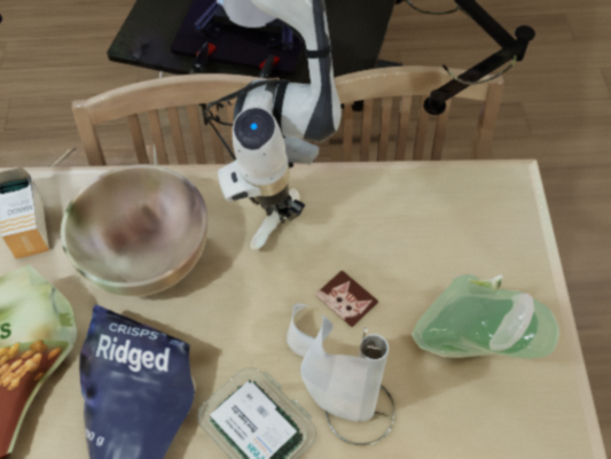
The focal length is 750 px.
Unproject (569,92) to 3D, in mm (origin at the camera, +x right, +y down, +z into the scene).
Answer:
(983, -511, 2786)

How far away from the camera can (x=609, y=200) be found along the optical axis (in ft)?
8.280

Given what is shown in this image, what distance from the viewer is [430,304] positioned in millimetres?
1475

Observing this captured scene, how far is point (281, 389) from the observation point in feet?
4.533

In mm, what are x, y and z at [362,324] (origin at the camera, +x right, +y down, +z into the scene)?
(111, 184, 1453)

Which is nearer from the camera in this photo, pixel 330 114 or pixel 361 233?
pixel 330 114

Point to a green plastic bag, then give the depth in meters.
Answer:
[452,327], 1.340 meters

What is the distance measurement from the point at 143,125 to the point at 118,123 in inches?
3.66

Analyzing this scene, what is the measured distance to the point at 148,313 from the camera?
57.69 inches

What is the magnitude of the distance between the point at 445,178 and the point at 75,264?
31.35 inches

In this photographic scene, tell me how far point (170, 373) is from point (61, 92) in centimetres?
178.8

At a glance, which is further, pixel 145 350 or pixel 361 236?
pixel 361 236

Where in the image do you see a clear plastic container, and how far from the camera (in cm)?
(241, 413), 130.5 cm

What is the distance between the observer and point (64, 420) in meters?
1.351

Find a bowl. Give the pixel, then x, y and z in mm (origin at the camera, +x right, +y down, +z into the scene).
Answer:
(108, 224), at (-404, -11, 1534)

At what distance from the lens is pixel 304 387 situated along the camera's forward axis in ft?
4.541

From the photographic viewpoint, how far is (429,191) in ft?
5.325

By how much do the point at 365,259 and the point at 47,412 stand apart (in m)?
0.671

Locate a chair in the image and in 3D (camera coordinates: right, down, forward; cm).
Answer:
[400,77], at (21.2, -33.8, 166.5)

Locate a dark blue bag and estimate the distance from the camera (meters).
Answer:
[153, 368], 1.314 meters

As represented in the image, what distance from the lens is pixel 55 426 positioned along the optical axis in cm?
134.5

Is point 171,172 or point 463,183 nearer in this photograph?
point 171,172

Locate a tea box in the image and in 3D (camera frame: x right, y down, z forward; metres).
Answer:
(17, 205), at (-0.574, -0.047, 1.495)
